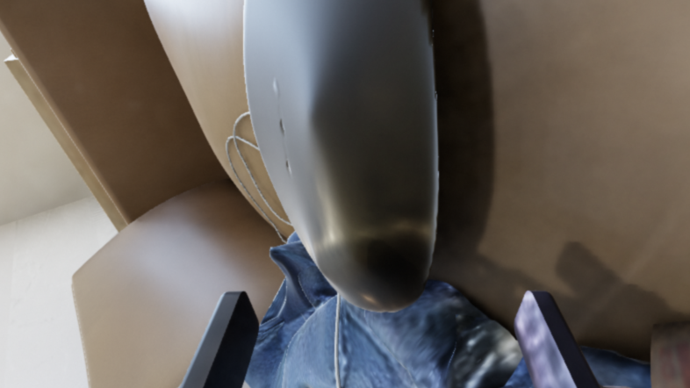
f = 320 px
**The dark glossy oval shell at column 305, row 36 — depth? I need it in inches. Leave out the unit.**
7

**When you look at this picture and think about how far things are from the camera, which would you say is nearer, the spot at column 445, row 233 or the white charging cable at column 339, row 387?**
spot at column 445, row 233

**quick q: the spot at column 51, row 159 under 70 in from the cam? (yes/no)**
yes

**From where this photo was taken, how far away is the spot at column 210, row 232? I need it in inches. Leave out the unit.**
30

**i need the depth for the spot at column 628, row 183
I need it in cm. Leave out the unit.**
11

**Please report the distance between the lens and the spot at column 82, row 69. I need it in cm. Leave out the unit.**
76

